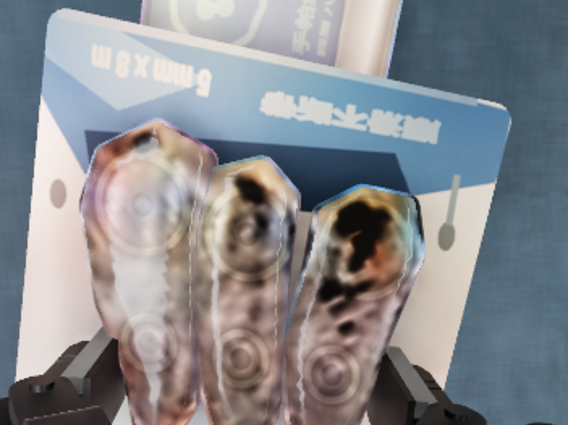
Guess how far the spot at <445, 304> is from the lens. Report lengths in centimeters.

15 cm

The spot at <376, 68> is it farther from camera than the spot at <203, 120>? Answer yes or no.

Yes

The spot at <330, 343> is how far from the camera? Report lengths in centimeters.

14 cm

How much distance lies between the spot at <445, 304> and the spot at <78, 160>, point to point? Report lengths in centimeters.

11 cm

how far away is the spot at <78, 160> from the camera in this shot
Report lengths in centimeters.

14 cm

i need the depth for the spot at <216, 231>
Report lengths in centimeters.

13 cm

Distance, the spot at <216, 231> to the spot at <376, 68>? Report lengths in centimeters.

7 cm

